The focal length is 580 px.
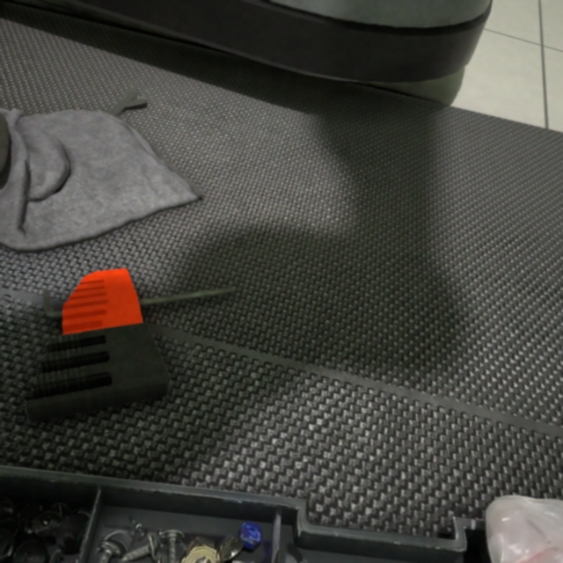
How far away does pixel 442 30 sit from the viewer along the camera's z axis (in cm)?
48.4

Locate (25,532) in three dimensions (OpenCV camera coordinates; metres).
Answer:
(-0.099, 0.097, 0.225)

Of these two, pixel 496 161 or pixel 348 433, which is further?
pixel 496 161

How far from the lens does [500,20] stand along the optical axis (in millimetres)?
802

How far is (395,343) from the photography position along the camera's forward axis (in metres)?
0.34

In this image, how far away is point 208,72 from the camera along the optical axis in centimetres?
54.2

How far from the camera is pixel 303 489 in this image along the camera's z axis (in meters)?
0.27

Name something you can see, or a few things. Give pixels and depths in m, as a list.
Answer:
- allen key [142,301]: 0.321 m

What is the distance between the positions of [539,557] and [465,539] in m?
0.03

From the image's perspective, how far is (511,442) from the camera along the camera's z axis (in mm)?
303

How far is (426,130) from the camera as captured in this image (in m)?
0.53

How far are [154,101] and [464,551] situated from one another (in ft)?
1.32

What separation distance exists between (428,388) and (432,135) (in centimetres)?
28.6

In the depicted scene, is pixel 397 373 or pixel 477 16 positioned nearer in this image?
pixel 397 373

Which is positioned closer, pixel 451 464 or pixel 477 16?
pixel 451 464

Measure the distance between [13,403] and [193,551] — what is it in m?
0.11

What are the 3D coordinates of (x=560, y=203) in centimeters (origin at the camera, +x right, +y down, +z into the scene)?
(23.0, -6.4, 48.0)

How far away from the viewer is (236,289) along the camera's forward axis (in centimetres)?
34.8
